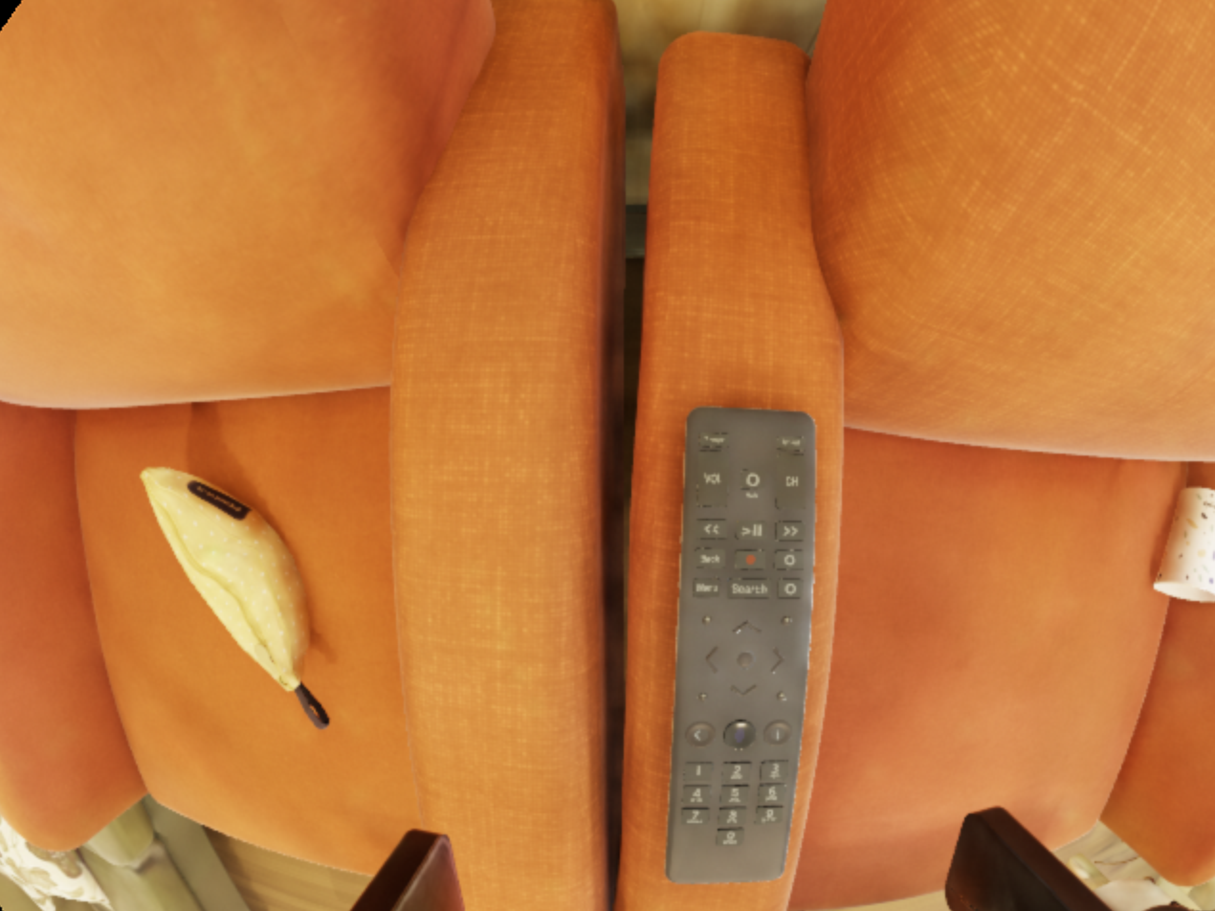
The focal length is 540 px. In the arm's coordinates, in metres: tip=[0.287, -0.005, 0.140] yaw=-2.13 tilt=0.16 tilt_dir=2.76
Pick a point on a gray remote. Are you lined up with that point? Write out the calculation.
Gray remote: at (756, 494)
Spot straight below the gripper: (678, 648)
Error right in the image ≈ 0.026 m
Error up in the image ≈ 0.049 m
Image right, in the arm's axes = (cos(yaw), sin(yaw)) = (cos(-2.13), sin(-2.13)) = (-0.531, -0.848)
Image up, in the arm's axes = (-sin(yaw), cos(yaw)) = (0.848, -0.531)
Move = error right * image right + error up * image up = 0.026 * (-0.531, -0.848) + 0.049 * (0.848, -0.531) = (0.028, -0.048) m
Target = tip + move = (0.287, -0.005) + (0.028, -0.048) = (0.315, -0.053) m
Distance to move = sqrt(0.028^2 + (-0.048)^2) = 0.056 m
Lined up (within 0.02 m)? 0.056 >= 0.02, so no
